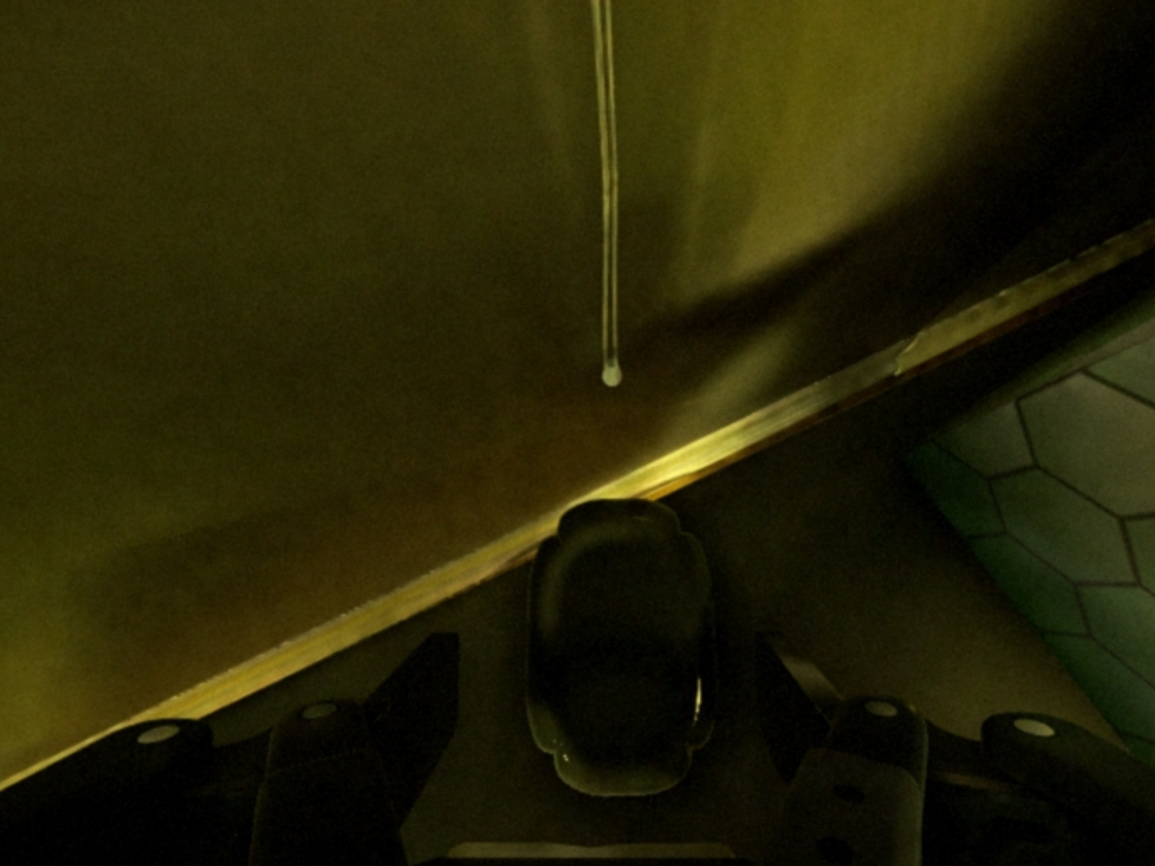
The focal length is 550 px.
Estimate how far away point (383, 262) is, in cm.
18.4
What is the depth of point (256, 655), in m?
0.661
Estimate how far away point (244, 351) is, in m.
0.191
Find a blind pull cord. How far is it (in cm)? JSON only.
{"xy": [596, 20], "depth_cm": 12.1}
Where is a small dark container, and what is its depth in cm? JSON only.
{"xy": [637, 616], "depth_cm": 12.9}
